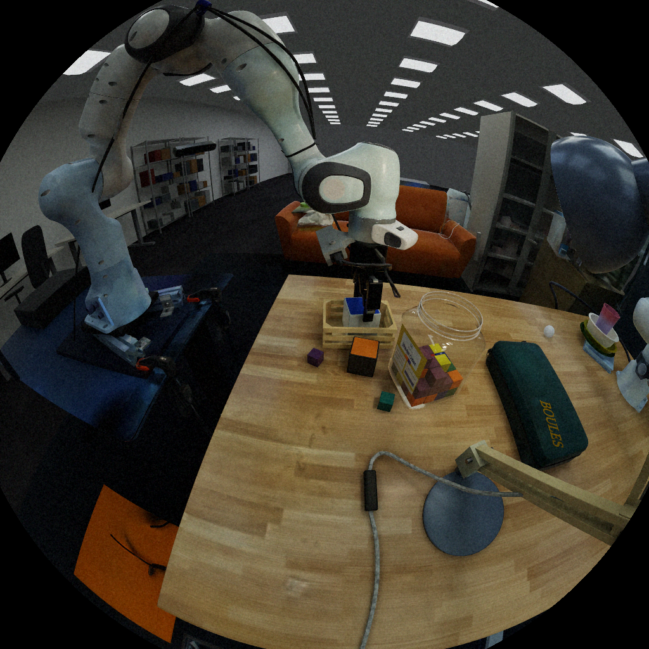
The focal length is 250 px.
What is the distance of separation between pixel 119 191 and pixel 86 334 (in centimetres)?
42.9

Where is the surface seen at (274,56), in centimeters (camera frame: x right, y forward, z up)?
(-6.7, 18.9, 35.6)

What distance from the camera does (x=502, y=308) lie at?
2.319 feet

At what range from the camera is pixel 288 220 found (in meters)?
1.968

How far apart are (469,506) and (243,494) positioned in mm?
346

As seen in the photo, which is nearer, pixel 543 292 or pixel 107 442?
pixel 107 442

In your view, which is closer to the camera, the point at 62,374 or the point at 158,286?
the point at 62,374

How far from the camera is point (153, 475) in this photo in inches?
33.30

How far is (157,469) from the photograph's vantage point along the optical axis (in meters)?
0.871

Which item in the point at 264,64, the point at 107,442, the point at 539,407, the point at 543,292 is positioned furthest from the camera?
the point at 543,292

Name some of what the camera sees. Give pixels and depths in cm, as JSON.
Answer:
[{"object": "lamp cable", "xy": [369, 494], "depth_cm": 29.6}, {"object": "clear plastic container", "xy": [423, 346], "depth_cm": 35.5}, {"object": "pink purple cup", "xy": [605, 317], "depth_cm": 47.0}, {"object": "desk lamp", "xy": [575, 201], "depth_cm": 11.1}, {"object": "dark green pouch", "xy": [540, 421], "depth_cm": 30.6}]

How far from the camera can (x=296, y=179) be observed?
0.401m

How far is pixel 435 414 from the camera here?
41.7 centimetres

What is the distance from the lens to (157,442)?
98.4 centimetres

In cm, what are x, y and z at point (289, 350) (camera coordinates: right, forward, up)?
(-7.6, 54.4, -5.8)

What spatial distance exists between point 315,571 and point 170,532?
3.130 ft

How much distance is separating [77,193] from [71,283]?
2.500 feet

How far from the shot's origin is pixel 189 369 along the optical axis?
54.70 inches
